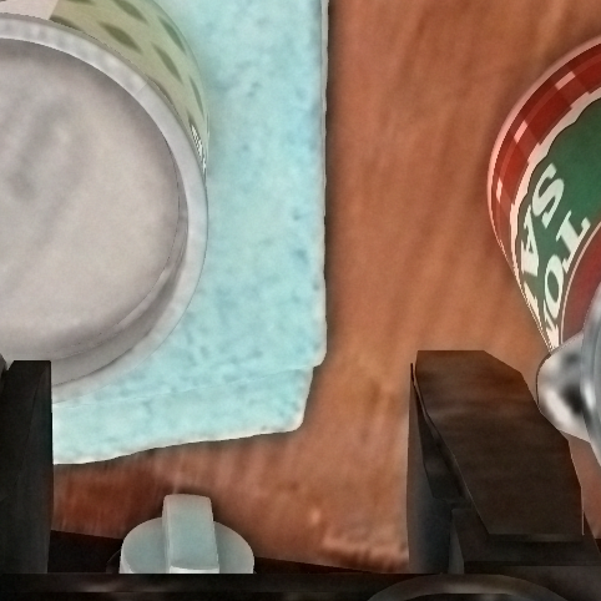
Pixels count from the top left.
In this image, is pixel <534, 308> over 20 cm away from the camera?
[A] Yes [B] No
A
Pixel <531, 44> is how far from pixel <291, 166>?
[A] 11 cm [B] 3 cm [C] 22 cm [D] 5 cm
D
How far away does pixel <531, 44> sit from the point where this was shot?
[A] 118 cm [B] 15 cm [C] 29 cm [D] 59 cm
C
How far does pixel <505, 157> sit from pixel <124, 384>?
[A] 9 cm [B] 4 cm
A
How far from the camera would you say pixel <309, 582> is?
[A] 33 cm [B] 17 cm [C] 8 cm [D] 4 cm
B
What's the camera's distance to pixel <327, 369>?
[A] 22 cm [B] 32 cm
B
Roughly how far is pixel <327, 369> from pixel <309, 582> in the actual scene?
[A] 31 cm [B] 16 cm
B
